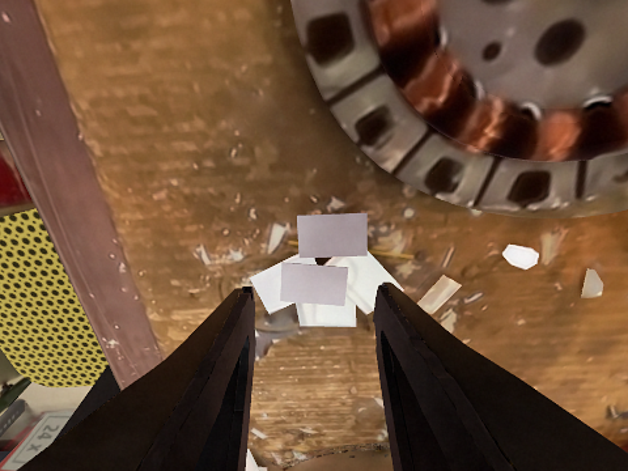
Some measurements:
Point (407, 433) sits 78 millimeters from the camera.
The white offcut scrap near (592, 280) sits 129 millimeters from the camera.
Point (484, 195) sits 99 millimeters from the camera.
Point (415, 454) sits 75 millimeters from the camera.
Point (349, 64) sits 82 millimeters from the camera.
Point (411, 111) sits 88 millimeters from the camera.
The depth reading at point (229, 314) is 79 millimeters.
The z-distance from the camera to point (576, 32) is 73 millimeters.
